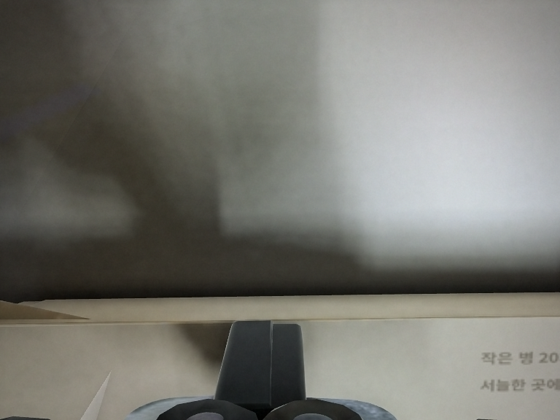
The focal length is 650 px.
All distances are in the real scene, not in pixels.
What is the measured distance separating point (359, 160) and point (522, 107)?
0.040 m

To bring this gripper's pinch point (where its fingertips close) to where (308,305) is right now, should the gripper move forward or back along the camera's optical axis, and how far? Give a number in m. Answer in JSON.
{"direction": "forward", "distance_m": 0.027}

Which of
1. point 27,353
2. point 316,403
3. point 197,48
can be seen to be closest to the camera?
point 316,403

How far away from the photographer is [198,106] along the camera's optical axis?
15.3 centimetres

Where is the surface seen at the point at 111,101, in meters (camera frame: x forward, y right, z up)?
(0.153, -0.040, 0.025)

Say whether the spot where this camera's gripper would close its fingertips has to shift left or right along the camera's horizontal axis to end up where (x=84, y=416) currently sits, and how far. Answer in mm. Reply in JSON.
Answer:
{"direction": "left", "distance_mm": 37}

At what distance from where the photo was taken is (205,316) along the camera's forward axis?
0.135m

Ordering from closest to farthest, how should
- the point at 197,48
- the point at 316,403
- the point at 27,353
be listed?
the point at 316,403 < the point at 27,353 < the point at 197,48

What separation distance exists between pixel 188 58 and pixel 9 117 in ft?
0.147

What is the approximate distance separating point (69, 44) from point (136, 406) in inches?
3.26

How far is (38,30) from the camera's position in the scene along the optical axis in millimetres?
151

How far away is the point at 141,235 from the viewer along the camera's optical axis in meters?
0.158

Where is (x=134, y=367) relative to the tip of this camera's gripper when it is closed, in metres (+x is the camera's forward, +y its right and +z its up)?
(0.014, -0.027, -0.001)

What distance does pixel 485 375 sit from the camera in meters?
0.131

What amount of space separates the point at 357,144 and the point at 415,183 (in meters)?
0.017

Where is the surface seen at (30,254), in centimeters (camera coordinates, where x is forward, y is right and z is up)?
(15.9, -6.1, -1.1)

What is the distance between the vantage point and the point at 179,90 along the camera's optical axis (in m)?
0.153

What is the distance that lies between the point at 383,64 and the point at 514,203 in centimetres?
4.6

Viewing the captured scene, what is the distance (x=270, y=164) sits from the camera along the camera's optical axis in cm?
15.5

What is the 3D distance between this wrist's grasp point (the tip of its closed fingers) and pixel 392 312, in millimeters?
33

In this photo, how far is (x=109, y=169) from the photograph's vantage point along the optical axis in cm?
15.6

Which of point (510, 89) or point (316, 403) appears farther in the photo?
point (510, 89)

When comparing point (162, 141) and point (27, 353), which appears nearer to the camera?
point (27, 353)

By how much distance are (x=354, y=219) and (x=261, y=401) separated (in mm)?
81

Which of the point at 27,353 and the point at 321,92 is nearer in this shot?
the point at 27,353

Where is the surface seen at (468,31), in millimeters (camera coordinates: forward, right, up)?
(150, 43, 41)

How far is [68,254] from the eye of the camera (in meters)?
0.159
